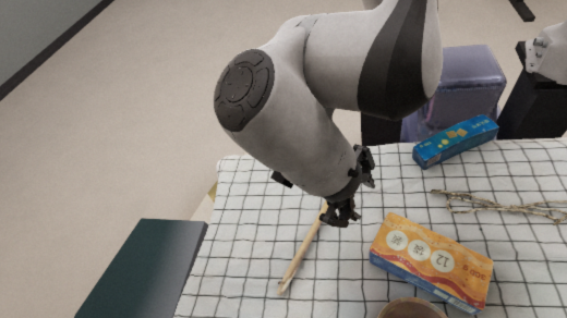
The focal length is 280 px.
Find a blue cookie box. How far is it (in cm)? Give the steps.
Location: (438, 144)
Endpoints: (413, 159), (494, 123)
Size in the image = √((494 - 413)² + (159 - 123)²) = 89 px
Real size ≈ 21.2 cm
Depth = focal length · real size / size in the image = 280 · 21.2 / 89 = 66.7 cm
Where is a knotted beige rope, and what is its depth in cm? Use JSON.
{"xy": [514, 207], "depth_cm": 56.7}
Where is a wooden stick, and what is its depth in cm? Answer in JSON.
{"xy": [287, 277], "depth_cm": 54.3}
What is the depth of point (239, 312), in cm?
53.2
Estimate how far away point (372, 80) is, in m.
0.231
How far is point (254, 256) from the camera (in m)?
0.594
